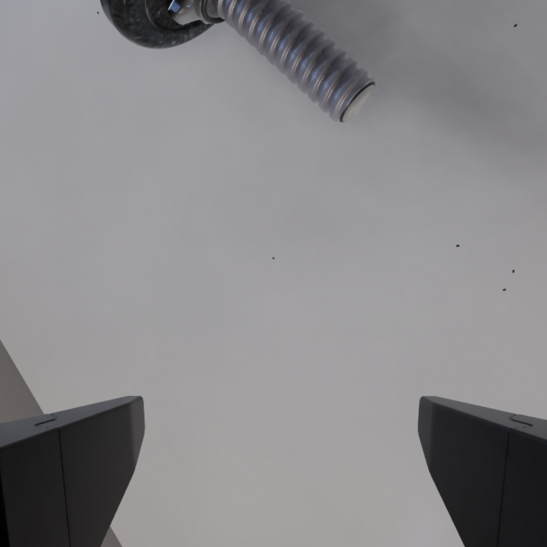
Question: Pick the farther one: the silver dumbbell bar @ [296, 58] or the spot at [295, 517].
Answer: The spot at [295, 517]

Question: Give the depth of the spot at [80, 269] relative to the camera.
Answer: 0.491 m

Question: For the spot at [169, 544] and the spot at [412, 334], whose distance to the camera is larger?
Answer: The spot at [169, 544]

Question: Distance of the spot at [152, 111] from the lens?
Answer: 0.405 m

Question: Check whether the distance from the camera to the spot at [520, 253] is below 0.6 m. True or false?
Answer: True

